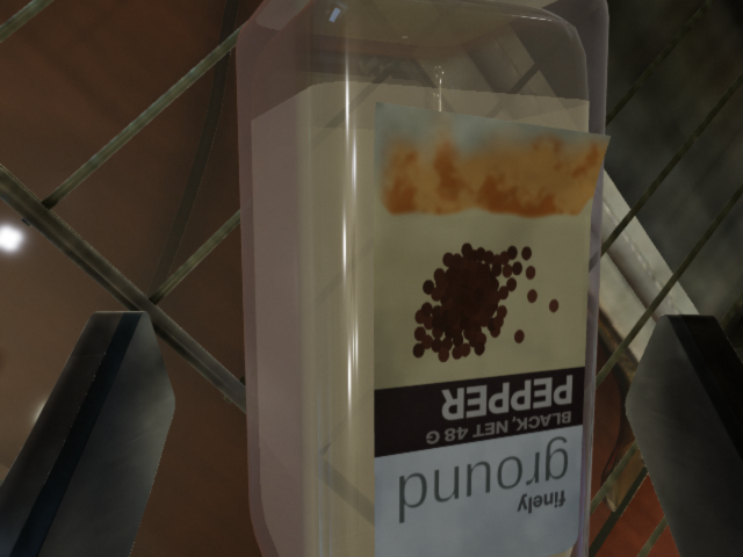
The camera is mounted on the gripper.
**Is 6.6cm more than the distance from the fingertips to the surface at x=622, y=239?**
no

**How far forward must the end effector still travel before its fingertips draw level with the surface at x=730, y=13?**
14.6cm

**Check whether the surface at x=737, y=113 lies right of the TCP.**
yes

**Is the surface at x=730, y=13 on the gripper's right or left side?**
right

